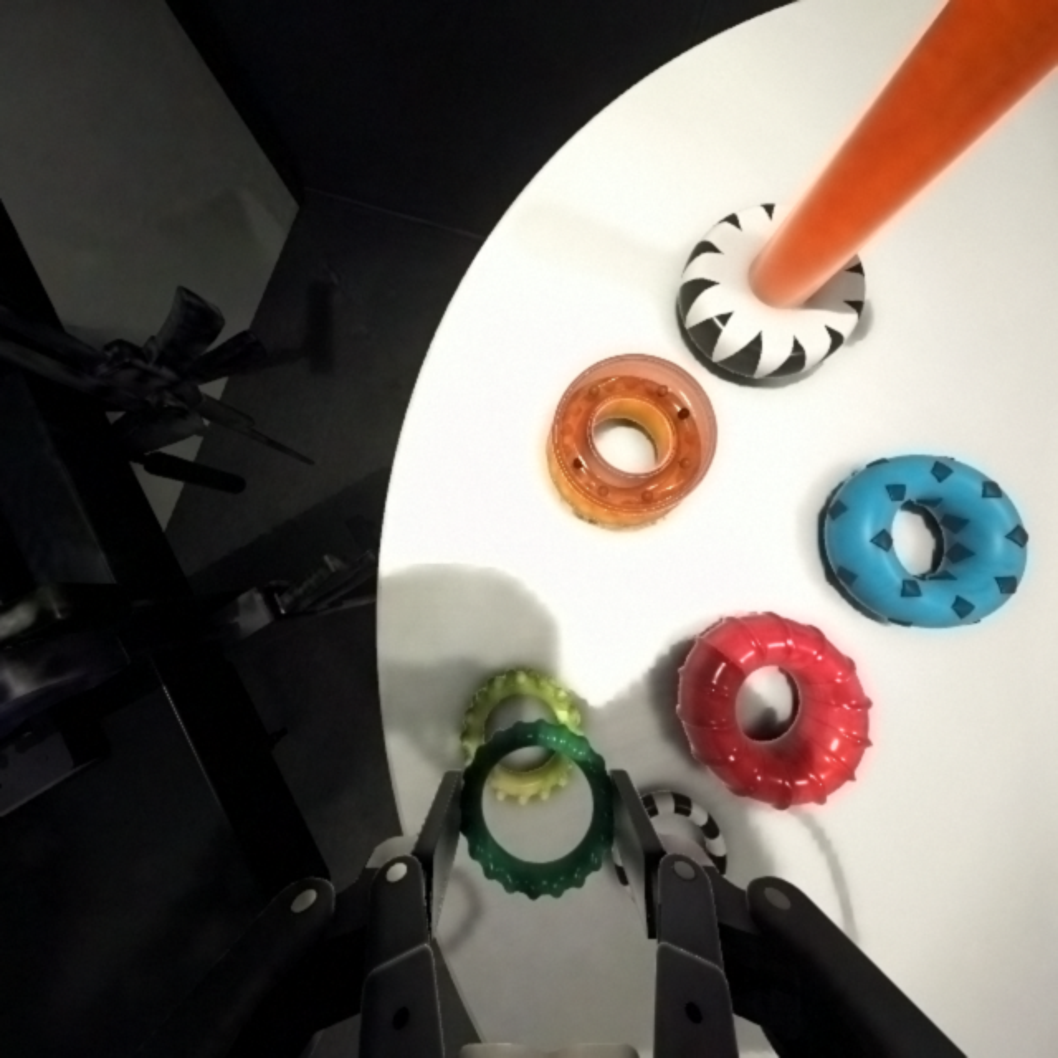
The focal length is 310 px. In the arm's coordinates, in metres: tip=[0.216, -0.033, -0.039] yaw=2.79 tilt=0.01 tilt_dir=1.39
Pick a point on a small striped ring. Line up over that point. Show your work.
Small striped ring: pixel (671, 799)
Where the gripper would land: (534, 719)
Offset right in the image ~ 0.074 m
Offset up in the image ~ -0.036 m
Image right, in the arm's axes = (cos(yaw), sin(yaw)) = (cos(2.79), sin(2.79)) = (-0.939, 0.344)
Image up, in the arm's axes = (-sin(yaw), cos(yaw)) = (-0.344, -0.939)
Move = offset right * image right + offset up * image up = 0.074 * (-0.939, 0.344) + (-0.036) * (-0.344, -0.939) = (-0.057, 0.059) m
New position = tip + move = (0.216, -0.033) + (-0.057, 0.059) = (0.159, 0.026) m
Distance to move = sqrt((-0.057)**2 + 0.059**2) = 0.082 m
Lined up to begin with (within 0.02 m)? 0.082 >= 0.02, so no
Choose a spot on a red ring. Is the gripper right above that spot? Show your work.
Red ring: pixel (734, 653)
Where the gripper would land: (534, 719)
Offset right in the image ~ 0.101 m
Offset up in the image ~ 0.045 m
Image right, in the arm's axes = (cos(yaw), sin(yaw)) = (cos(2.79), sin(2.79)) = (-0.939, 0.344)
Image up, in the arm's axes = (-sin(yaw), cos(yaw)) = (-0.344, -0.939)
Move = offset right * image right + offset up * image up = 0.101 * (-0.939, 0.344) + 0.045 * (-0.344, -0.939) = (-0.110, -0.008) m
New position = tip + move = (0.216, -0.033) + (-0.110, -0.008) = (0.106, -0.041) m
Distance to move = sqrt((-0.110)**2 + (-0.008)**2) = 0.110 m
Lined up (within 0.02 m)? 0.110 >= 0.02, so no
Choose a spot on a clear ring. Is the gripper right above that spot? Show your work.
Clear ring: pixel (662, 488)
Where the gripper would land: (534, 719)
Offset right in the image ~ 0.059 m
Offset up in the image ~ 0.125 m
Image right, in the arm's axes = (cos(yaw), sin(yaw)) = (cos(2.79), sin(2.79)) = (-0.939, 0.344)
Image up, in the arm's axes = (-sin(yaw), cos(yaw)) = (-0.344, -0.939)
Move = offset right * image right + offset up * image up = 0.059 * (-0.939, 0.344) + 0.125 * (-0.344, -0.939) = (-0.098, -0.097) m
New position = tip + move = (0.216, -0.033) + (-0.098, -0.097) = (0.118, -0.130) m
Distance to move = sqrt((-0.098)**2 + (-0.097)**2) = 0.138 m
Lined up (within 0.02 m)? 0.138 >= 0.02, so no
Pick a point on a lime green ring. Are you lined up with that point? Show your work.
Lime green ring: pixel (538, 683)
Where the gripper would land: (534, 719)
Offset right in the image ~ 0.001 m
Offset up in the image ~ 0.025 m
Image right, in the arm's axes = (cos(yaw), sin(yaw)) = (cos(2.79), sin(2.79)) = (-0.939, 0.344)
Image up, in the arm's axes = (-sin(yaw), cos(yaw)) = (-0.344, -0.939)
Move = offset right * image right + offset up * image up = 0.001 * (-0.939, 0.344) + 0.025 * (-0.344, -0.939) = (-0.010, -0.023) m
New position = tip + move = (0.216, -0.033) + (-0.010, -0.023) = (0.206, -0.056) m
Distance to move = sqrt((-0.010)**2 + (-0.023)**2) = 0.025 m
Lined up (within 0.02 m)? 0.025 >= 0.02, so no
